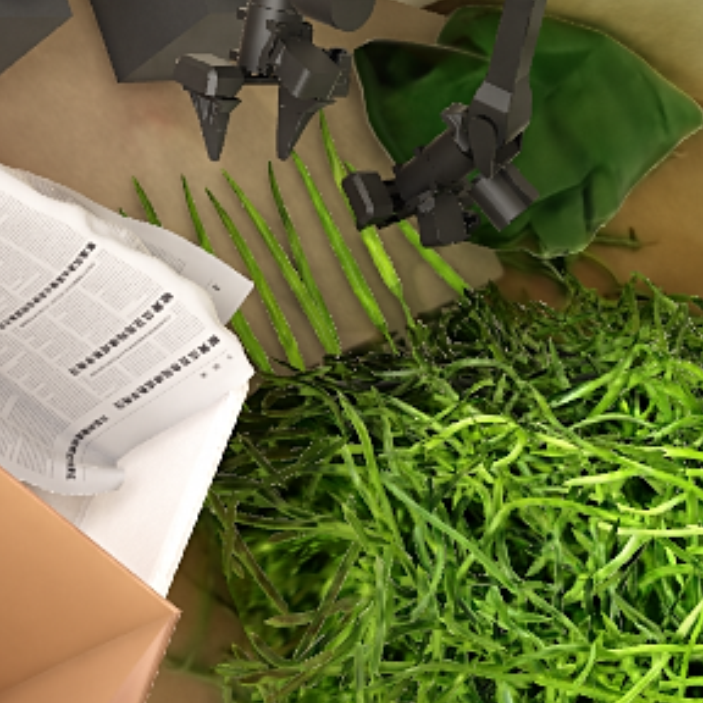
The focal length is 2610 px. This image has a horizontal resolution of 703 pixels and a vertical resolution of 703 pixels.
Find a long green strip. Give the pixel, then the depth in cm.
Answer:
[316,198], 326.3 cm

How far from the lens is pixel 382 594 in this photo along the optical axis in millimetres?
2868

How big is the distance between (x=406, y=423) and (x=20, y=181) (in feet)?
2.110

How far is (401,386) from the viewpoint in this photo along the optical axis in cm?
309.7

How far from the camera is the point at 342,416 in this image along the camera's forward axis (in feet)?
9.808

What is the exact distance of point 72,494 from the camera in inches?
108.20

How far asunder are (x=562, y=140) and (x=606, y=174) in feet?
0.322

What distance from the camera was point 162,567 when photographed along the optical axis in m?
2.578

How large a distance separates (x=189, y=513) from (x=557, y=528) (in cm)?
53.3

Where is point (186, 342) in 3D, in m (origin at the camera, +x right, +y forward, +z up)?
(-0.170, 2.701, 0.009)

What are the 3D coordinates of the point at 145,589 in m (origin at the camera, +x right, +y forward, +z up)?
(-0.181, 2.312, -0.209)

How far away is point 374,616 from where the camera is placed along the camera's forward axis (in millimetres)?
2888

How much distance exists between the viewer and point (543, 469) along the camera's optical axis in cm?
305.4

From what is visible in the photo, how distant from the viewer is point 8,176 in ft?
8.534
